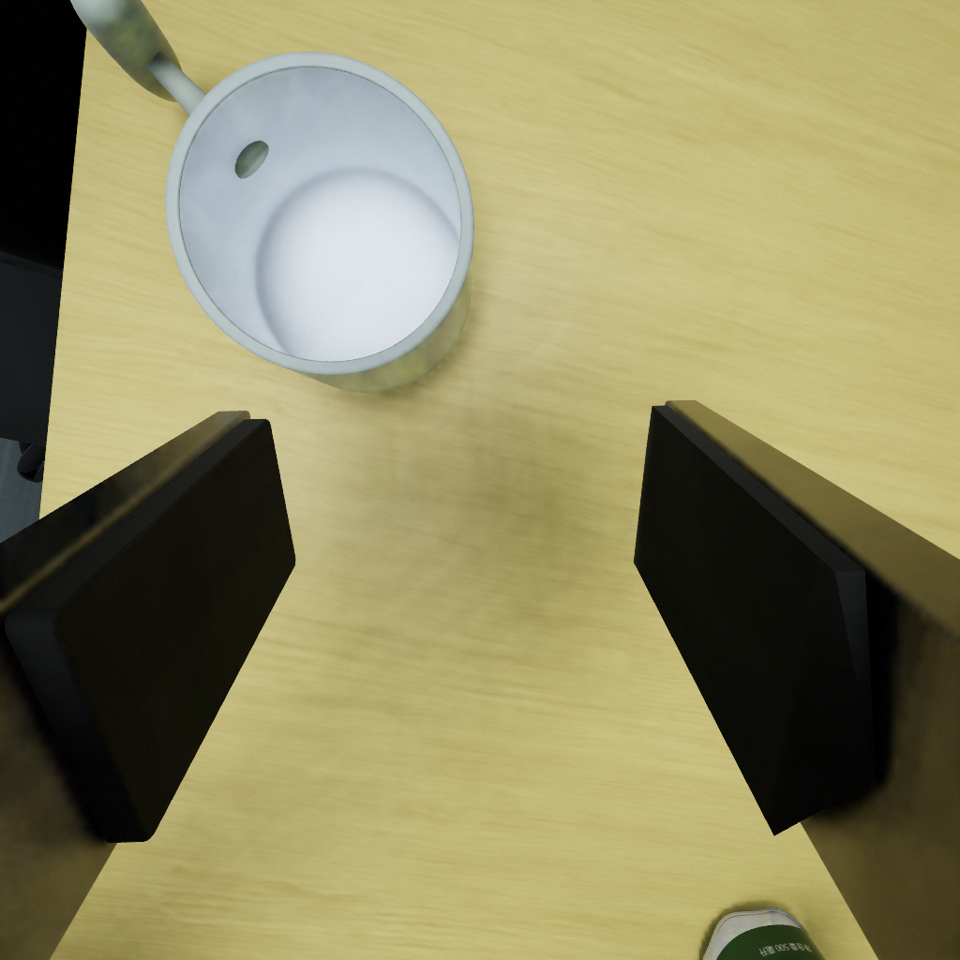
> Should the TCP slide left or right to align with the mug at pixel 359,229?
left
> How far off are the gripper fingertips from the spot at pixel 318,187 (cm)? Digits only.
19.2
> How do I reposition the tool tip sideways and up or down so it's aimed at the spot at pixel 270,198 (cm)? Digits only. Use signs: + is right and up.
-7.2, 4.6
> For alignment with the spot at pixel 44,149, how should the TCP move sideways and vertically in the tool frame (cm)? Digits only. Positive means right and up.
-21.4, 7.3
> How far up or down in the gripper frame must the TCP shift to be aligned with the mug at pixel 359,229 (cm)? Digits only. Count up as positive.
3.6
